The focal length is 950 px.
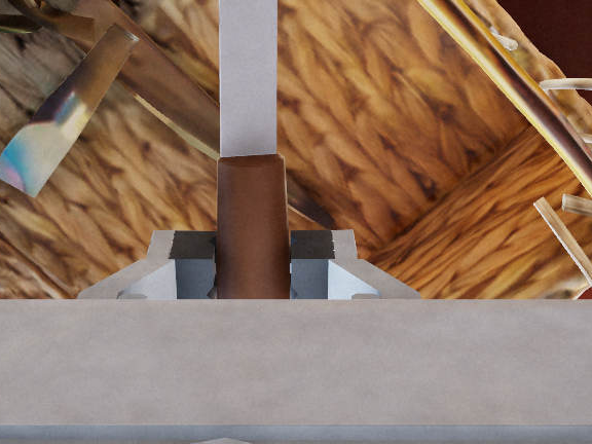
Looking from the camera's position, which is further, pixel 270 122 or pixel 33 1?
pixel 33 1

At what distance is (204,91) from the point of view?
42.1 centimetres

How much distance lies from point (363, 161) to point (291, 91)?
4.8cm

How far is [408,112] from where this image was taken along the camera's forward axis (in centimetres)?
44.1

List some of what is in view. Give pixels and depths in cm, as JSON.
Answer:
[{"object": "small flat cutter", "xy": [13, 164], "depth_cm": 44.5}]

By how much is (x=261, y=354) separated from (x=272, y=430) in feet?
0.059

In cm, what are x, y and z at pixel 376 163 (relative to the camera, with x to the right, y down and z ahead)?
(3.8, -2.8, 45.2)

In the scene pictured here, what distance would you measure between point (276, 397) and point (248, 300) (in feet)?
0.099

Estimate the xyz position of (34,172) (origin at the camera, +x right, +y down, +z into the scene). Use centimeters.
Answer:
(-12.4, -2.4, 44.6)

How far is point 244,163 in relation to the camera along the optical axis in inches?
7.94

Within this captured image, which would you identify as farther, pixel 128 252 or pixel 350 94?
pixel 128 252

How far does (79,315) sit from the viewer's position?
0.163 meters

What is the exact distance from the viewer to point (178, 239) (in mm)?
211

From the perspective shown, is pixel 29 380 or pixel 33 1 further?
pixel 33 1

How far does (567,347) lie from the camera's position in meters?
0.156

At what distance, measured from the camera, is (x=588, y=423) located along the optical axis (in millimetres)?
139

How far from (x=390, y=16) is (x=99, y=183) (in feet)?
0.522

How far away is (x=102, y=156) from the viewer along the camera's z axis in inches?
17.79
